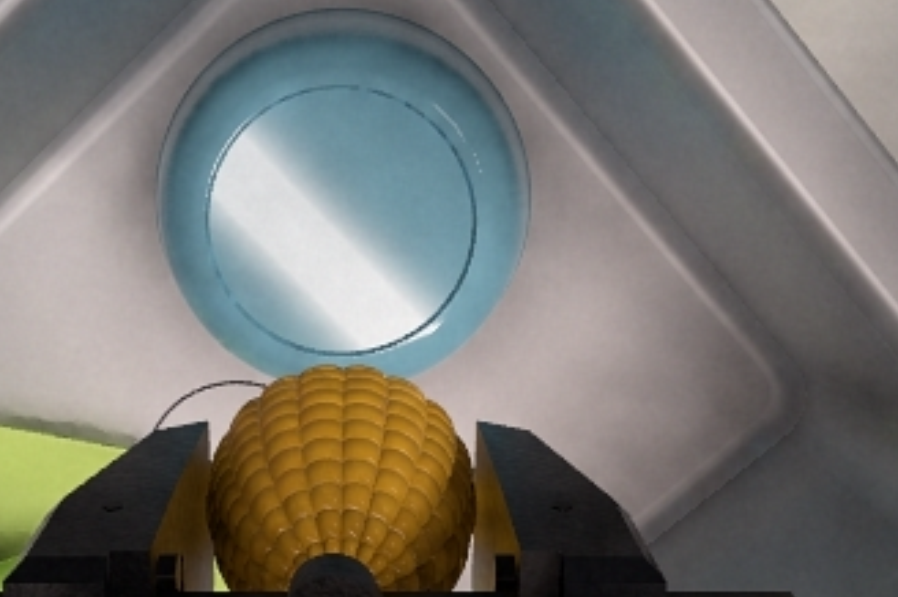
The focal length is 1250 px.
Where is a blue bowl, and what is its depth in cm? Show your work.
Position in the image: (264, 198)
Opposite edges: (156, 194), (530, 194)
Size in the image = 530 − 156 = 374 px
True size ≈ 6.9 cm
Depth = focal length × true size ÷ size in the image = 1250 × 6.9 ÷ 374 = 23.1 cm
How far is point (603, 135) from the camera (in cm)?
24.5
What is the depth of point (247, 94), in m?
0.220
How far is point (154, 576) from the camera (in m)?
0.128
